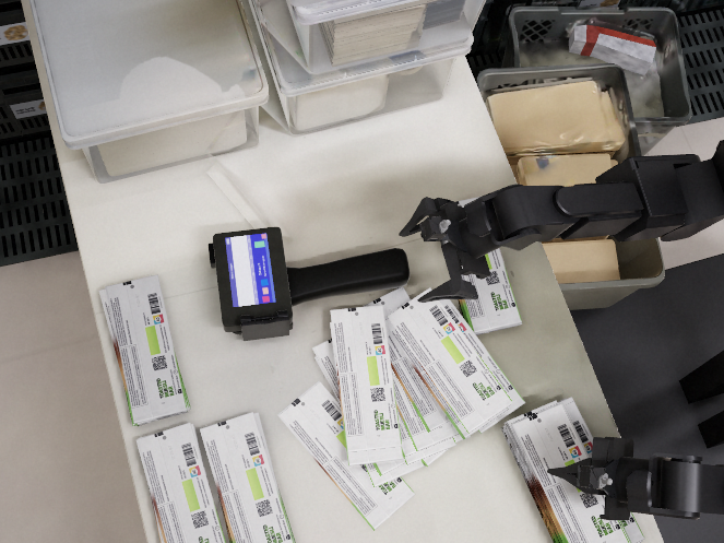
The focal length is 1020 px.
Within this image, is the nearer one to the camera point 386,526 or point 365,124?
point 386,526

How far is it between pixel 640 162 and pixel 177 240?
688 mm

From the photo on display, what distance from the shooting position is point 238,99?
144.2cm

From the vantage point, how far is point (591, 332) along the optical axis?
6.901 ft

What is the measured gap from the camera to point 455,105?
166.0 centimetres

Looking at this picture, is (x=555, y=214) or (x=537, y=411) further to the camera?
(x=537, y=411)

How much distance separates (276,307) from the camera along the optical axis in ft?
4.766

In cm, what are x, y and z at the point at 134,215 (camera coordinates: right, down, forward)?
(-34.6, -8.5, 155.9)

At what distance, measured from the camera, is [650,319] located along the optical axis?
212.2 cm

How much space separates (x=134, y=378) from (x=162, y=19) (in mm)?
519

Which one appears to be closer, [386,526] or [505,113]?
[386,526]

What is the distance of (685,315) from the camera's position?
2.130m

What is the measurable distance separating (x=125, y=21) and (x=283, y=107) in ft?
0.925

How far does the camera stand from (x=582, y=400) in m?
1.503

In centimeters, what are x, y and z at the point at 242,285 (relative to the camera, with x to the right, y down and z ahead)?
(-17.0, 2.0, 146.0)

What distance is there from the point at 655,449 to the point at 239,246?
1013 millimetres

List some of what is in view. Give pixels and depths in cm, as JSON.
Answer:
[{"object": "black handheld inkjet printer", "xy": [244, 293], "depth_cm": 145.6}]

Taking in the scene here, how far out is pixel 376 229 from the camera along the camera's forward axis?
1.576m
